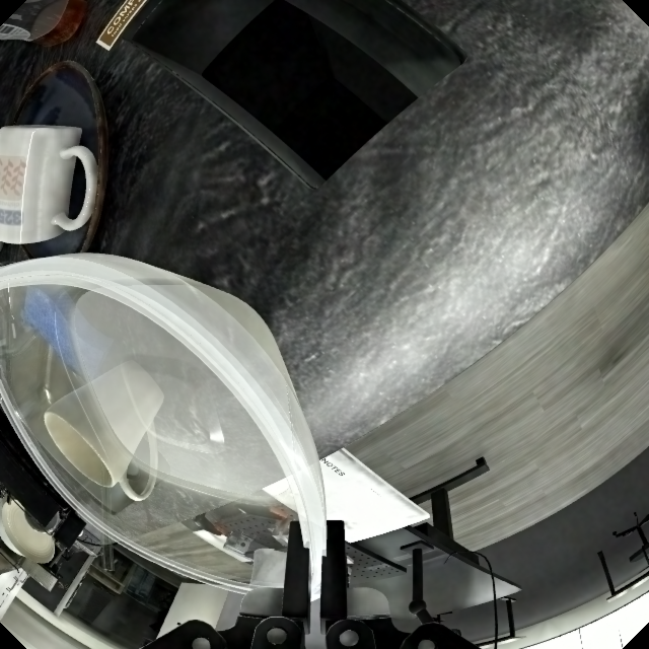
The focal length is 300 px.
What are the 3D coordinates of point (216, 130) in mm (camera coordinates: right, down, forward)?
(-76, -137, 174)

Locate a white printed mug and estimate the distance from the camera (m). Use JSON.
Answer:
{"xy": [27, 170], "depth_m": 0.128}

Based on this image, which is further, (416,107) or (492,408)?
(492,408)

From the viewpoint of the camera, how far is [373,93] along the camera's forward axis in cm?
60.6

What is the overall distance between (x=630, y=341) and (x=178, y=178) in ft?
5.962

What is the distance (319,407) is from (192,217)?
0.188 meters

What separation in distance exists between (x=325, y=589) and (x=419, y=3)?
11.89 inches

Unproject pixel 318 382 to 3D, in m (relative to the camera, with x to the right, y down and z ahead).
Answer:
(-0.005, 0.048, 0.246)

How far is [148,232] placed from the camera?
214 mm

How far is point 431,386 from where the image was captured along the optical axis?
0.761 feet

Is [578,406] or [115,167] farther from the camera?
[578,406]

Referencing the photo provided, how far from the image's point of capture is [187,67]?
0.241 meters

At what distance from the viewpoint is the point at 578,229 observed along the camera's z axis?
0.526 ft

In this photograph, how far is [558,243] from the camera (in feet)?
0.553

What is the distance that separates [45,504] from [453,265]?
40.85 inches

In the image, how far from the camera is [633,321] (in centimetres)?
92.3

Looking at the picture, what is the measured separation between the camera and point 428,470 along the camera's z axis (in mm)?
1445
